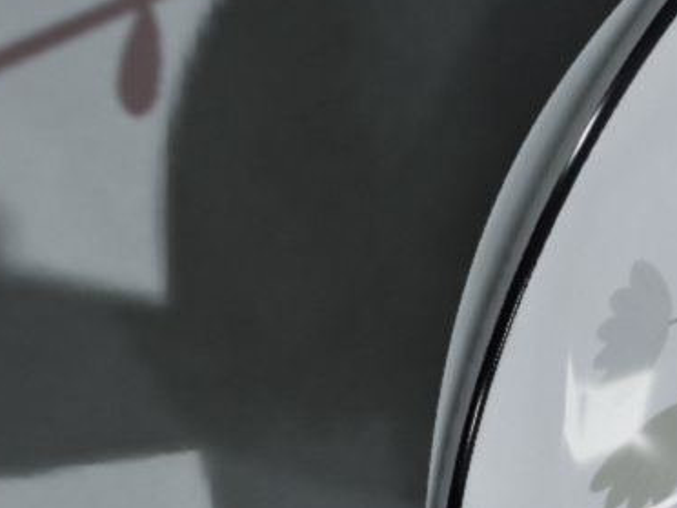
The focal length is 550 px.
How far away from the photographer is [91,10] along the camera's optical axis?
2.96 inches

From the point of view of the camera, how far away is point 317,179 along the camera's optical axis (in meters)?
0.091

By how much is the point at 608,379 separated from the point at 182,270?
0.265ft

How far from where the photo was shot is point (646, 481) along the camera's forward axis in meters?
0.122

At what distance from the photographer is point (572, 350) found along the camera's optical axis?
9.7 centimetres

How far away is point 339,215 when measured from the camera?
0.095 meters

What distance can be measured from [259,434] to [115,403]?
0.024m

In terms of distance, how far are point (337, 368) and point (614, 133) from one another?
0.064 meters

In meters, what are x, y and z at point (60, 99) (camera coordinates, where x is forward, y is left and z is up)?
(0.078, 0.033, 0.020)

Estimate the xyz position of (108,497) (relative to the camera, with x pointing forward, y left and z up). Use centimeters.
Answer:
(10.1, 3.4, -3.8)

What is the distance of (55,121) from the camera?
0.079 m

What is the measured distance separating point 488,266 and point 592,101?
1.6 centimetres

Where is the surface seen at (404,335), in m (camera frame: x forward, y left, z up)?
(0.108, -0.014, -0.015)

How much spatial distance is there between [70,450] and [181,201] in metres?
0.041

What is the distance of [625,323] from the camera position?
100 millimetres

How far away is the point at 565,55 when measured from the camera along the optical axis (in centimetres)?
9.5

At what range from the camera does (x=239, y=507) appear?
0.361 feet
